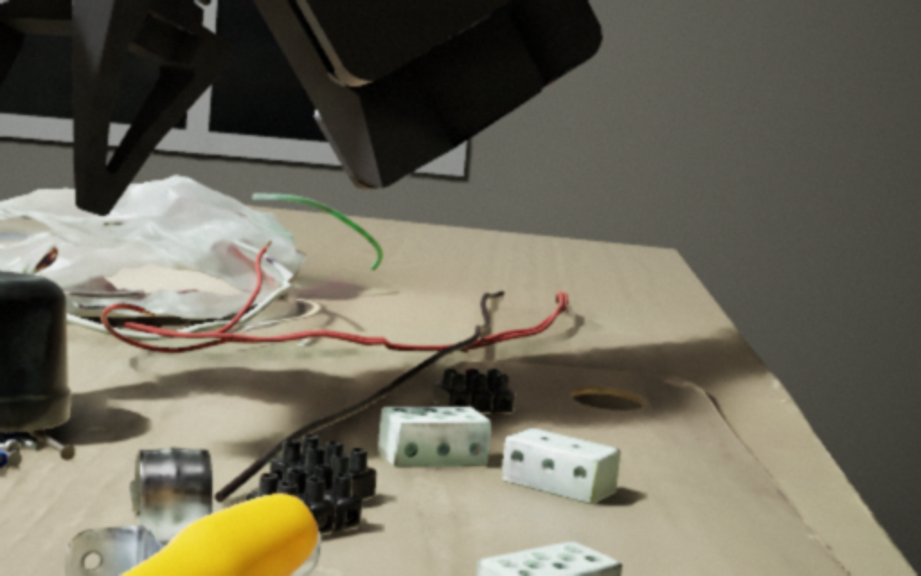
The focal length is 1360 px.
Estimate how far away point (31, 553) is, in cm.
38.2
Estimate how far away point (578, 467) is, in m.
0.481
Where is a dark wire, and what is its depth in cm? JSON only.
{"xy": [249, 476], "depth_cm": 45.4}
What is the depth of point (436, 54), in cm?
28.6
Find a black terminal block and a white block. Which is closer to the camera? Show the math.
Black terminal block: pixel (477, 393), depth ≈ 59.2 cm
White block: pixel (574, 468), depth ≈ 48.0 cm
Compare the depths: 48.0 < 59.2
Answer: white block
